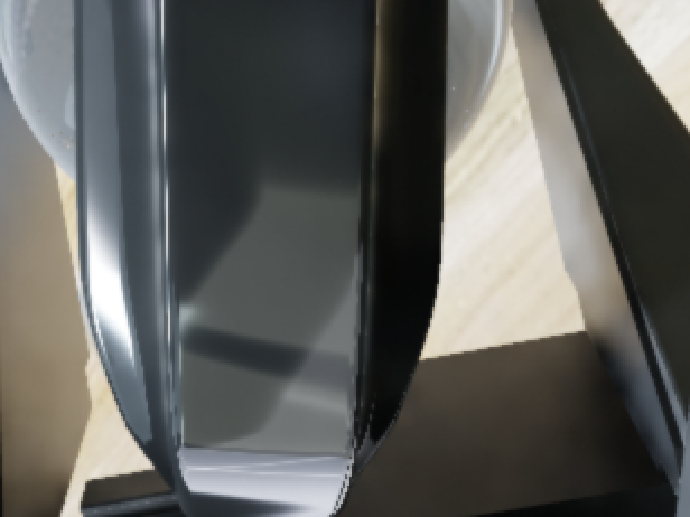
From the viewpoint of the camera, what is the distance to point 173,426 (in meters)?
0.122

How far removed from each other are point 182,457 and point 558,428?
0.289ft

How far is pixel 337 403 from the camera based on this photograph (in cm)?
12.1

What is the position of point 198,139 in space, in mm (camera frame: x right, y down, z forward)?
(-10, -8, 110)

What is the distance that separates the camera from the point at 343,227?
4.47 inches

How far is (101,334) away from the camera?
14.2 centimetres

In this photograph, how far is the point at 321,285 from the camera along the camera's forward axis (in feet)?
0.379

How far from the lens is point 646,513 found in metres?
0.186

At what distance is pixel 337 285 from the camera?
0.116 m

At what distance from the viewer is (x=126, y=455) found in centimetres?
70.8

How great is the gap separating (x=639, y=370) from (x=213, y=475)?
2.45 inches

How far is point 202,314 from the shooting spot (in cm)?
11.6

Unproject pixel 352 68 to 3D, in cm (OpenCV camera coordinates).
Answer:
(0.1, -1.3, 10.9)

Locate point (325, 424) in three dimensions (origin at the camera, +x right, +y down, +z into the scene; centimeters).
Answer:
(-0.1, 1.3, 12.3)

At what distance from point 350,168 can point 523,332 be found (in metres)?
0.344
